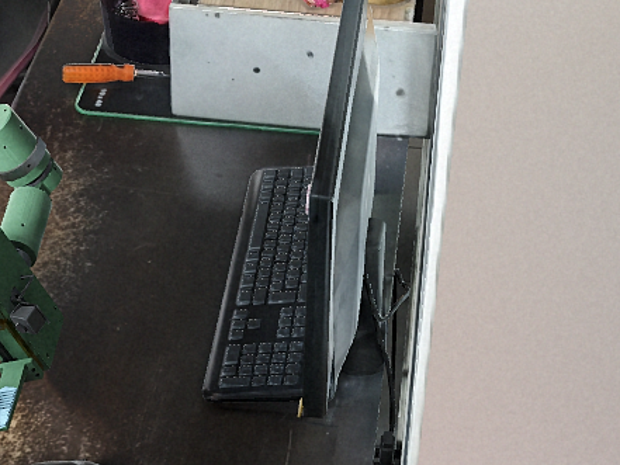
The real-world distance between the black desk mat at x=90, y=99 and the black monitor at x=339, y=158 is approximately 2.7 feet.
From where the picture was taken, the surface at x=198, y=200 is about 7.2 feet away.
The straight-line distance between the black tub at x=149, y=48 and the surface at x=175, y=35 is 0.6 feet.
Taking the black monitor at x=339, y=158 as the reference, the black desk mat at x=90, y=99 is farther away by 2.4 feet.
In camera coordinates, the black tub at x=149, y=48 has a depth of 7.9 feet.
